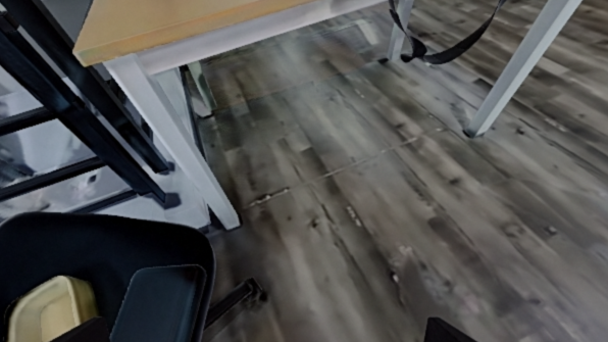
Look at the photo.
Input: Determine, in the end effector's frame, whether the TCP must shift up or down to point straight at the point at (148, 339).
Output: Down.
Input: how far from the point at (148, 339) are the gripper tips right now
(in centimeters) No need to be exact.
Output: ~22 cm.
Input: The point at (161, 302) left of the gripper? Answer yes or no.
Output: Yes.
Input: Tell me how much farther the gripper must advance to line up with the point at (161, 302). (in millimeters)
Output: ~140 mm.
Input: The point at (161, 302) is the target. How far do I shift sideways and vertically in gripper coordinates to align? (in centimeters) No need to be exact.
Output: Left 11 cm, down 12 cm.
